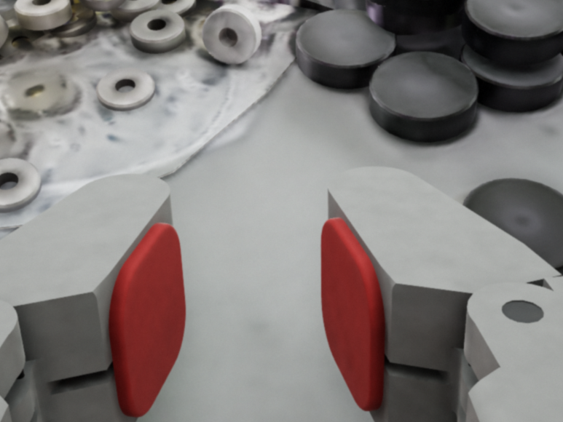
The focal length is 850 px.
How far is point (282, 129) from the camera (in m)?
0.266
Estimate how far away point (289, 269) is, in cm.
22.8
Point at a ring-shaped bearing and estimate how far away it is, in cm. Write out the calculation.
Pixel: (108, 100)
Opposite edges: (96, 89), (155, 89)
Size in the image = 155 - 96 = 59 px
Actual size ~ 1.9 cm
Distance from the camera = focal length * actual size / size in the image = 850 * 1.9 / 59 = 27.4 cm
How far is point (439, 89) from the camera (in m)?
0.263
